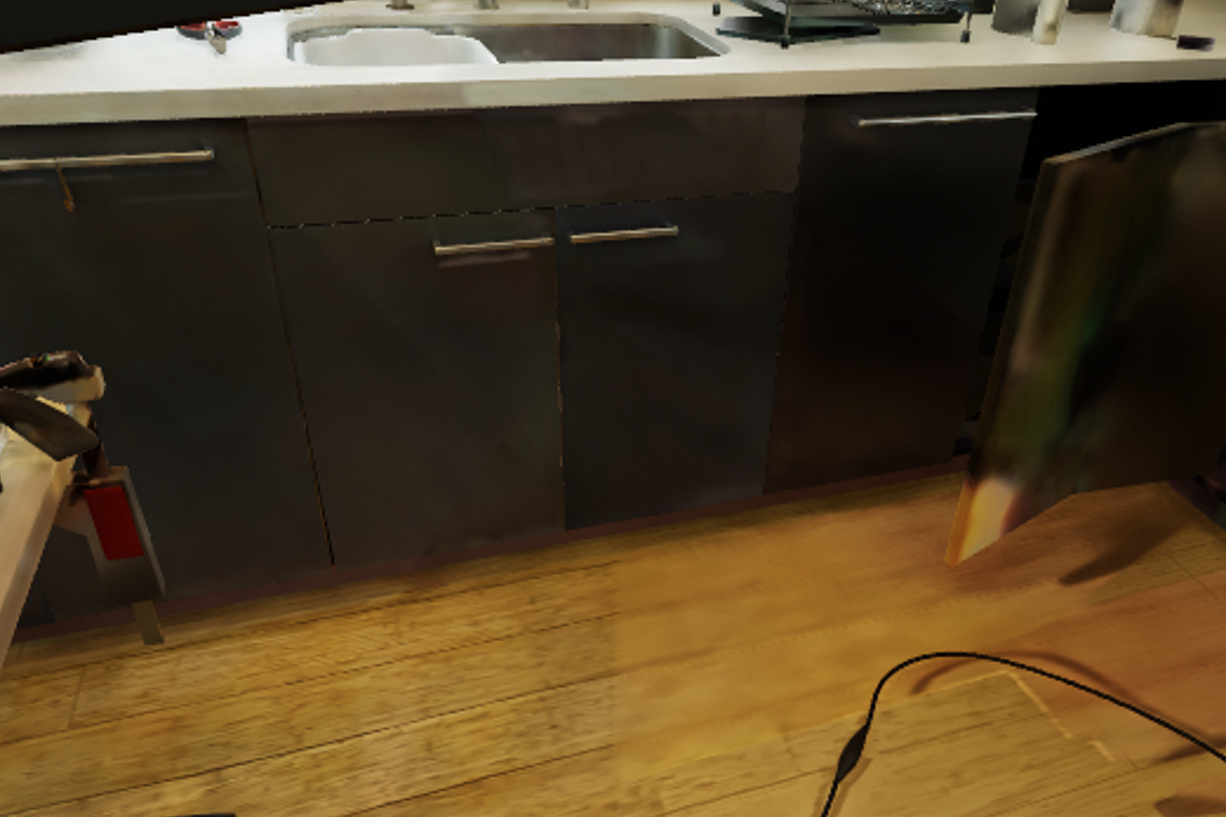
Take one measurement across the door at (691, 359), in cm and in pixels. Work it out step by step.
Physical span ≈ 39.7 cm
Endpoints: (557, 364), (775, 357)
Apparent span = √((775 - 557)² + (364 - 357)²) = 218 px
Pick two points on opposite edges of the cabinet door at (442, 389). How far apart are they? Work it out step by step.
Physical span ≈ 40.0 cm
Endpoints: (301, 399), (559, 381)
Apparent span = √((559 - 301)² + (399 - 381)²) = 259 px
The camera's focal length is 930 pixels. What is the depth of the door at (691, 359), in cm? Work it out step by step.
Distance from the camera = focal length · physical span / apparent span = 930 · 39.7 / 218 = 169.4 cm
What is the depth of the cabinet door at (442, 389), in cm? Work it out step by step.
Distance from the camera = focal length · physical span / apparent span = 930 · 40.0 / 259 = 143.6 cm
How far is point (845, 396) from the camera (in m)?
1.790
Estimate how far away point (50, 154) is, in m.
1.154
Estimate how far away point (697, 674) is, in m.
1.583
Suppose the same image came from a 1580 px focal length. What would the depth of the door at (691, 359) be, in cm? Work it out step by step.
Distance from the camera = focal length · physical span / apparent span = 1580 · 39.7 / 218 = 287.7 cm
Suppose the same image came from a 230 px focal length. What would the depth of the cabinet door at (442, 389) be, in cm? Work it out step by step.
Distance from the camera = focal length · physical span / apparent span = 230 · 40.0 / 259 = 35.5 cm
